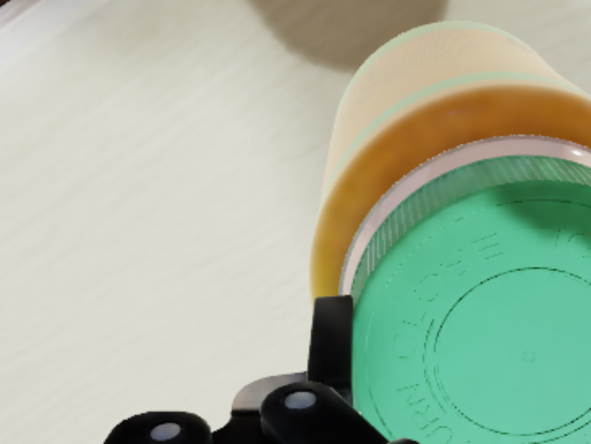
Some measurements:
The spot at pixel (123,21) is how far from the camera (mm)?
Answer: 415
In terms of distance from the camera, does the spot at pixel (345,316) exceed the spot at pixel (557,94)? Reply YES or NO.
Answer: NO.
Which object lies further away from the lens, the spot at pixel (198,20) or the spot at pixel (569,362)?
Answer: spot at pixel (198,20)
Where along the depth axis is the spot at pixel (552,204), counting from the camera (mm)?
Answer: 147
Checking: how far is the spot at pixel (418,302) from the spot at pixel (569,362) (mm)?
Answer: 32
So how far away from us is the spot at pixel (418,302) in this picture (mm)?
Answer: 155
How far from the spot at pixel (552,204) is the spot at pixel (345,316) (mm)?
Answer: 42
